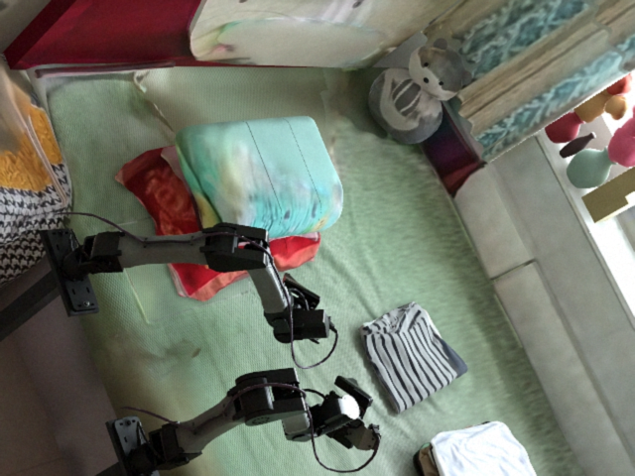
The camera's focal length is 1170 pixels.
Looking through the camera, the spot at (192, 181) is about 2.79 m away.
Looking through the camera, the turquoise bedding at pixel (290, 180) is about 2.93 m away.
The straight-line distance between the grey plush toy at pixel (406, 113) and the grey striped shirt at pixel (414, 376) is 0.87 m.
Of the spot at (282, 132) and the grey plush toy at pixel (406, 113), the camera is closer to the spot at (282, 132).
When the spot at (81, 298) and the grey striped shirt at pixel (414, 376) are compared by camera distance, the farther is the grey striped shirt at pixel (414, 376).
